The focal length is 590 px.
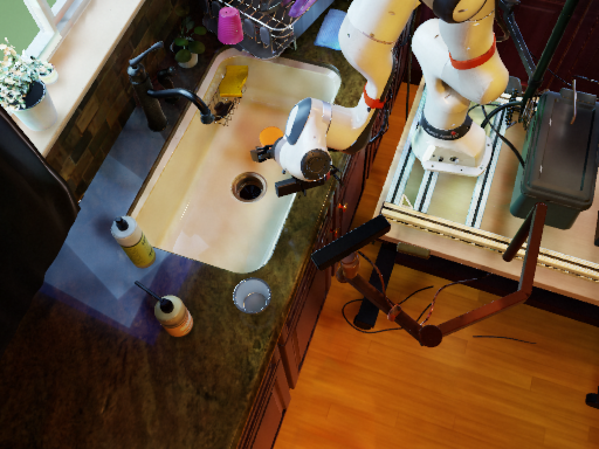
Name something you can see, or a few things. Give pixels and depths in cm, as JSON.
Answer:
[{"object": "bowl", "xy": [250, 291], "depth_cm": 145.2}, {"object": "faucet spout", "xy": [178, 92], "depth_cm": 143.5}, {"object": "potted plant", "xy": [16, 98], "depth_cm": 125.2}, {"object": "yellow sponge", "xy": [227, 90], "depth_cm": 182.8}, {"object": "sink side sprayer", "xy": [165, 76], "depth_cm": 164.3}, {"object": "dish soap bottle", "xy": [135, 246], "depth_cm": 138.8}]

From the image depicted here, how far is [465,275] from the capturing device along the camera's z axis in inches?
87.17

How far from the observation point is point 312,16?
177.8 centimetres

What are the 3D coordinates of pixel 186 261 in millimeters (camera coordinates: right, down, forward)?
(-287, 94, 1504)

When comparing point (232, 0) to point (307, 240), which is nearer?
point (307, 240)

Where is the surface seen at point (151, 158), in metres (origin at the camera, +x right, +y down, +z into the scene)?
(-0.414, -0.185, 1.654)

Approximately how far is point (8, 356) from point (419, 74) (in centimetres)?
215.0

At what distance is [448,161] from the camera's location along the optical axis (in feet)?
5.33

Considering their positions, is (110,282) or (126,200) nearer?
(110,282)

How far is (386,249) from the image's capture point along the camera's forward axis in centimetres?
233.8

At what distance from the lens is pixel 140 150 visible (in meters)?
1.67

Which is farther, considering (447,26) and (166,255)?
(166,255)

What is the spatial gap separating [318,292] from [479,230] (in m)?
0.63

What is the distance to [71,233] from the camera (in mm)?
1555

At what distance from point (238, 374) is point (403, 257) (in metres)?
1.06

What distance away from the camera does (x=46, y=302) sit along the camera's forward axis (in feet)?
4.82

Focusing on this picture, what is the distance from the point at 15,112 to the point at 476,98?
3.359ft

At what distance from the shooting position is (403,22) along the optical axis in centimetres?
108.2
